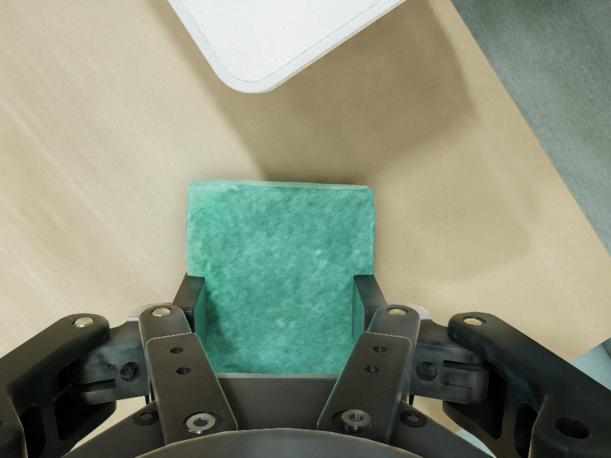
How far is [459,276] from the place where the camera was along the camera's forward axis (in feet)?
0.68

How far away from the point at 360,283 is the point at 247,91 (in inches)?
3.26

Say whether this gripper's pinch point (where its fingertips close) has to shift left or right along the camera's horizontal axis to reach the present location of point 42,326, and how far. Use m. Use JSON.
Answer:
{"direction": "left", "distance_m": 0.092}

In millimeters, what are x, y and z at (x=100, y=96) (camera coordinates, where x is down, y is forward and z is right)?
(-46, 185, -71)

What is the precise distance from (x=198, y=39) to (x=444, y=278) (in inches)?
5.41

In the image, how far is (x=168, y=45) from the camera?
7.17 inches

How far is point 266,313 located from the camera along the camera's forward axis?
0.18 m

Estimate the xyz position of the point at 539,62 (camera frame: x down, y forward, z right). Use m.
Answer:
(-0.107, 0.357, 0.150)

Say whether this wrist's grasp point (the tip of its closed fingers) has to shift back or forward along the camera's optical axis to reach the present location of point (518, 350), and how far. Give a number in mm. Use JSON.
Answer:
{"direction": "back", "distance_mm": 68}

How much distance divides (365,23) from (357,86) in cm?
8.4

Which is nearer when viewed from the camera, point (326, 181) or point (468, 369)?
point (468, 369)

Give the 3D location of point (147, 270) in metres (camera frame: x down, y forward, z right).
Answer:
(0.015, 0.202, -0.059)

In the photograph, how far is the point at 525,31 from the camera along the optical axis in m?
0.35

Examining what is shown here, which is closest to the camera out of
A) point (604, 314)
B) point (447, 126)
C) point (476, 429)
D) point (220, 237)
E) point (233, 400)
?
point (233, 400)

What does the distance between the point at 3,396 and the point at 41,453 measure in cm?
2.2

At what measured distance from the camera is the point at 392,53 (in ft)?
0.61

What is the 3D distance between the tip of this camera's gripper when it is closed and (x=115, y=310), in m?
0.07

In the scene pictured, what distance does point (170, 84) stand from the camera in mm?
185

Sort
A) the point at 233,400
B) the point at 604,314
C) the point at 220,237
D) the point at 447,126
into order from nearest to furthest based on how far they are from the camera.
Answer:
the point at 233,400 → the point at 220,237 → the point at 447,126 → the point at 604,314

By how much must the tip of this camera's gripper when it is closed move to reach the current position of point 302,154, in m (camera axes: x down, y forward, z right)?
(-0.049, 0.000, 0.008)

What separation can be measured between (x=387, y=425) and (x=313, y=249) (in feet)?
0.29

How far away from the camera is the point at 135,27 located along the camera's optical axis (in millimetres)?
180

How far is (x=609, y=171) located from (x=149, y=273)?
315 mm

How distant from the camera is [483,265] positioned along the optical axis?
0.21 metres

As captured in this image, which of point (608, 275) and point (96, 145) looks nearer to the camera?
point (96, 145)

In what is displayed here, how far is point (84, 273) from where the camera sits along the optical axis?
20.1 cm

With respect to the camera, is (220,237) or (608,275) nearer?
(220,237)
